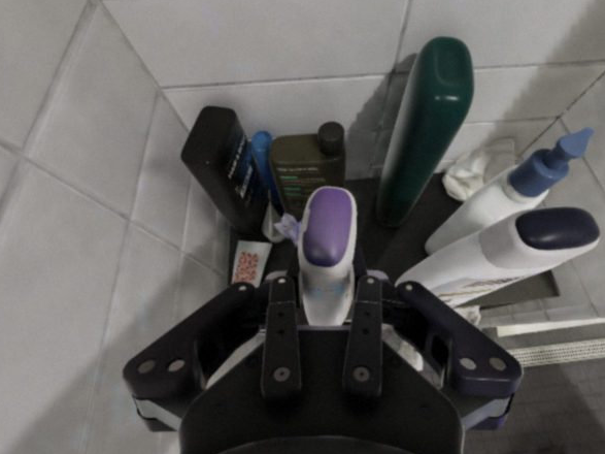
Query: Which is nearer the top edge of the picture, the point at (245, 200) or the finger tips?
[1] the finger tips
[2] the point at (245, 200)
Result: [2] the point at (245, 200)
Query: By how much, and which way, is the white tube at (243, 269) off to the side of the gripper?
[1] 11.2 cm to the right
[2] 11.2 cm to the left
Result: [2] 11.2 cm to the left
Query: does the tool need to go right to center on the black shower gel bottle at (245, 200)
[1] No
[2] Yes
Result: [1] No
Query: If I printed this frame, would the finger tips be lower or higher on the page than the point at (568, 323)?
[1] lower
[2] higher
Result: [2] higher
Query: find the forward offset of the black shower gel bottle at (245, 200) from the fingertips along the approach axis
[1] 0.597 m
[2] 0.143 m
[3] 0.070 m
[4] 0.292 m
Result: [2] 0.143 m
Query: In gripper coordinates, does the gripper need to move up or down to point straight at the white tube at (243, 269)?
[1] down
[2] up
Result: [1] down
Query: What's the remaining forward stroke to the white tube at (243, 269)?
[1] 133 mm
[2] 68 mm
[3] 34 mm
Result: [1] 133 mm
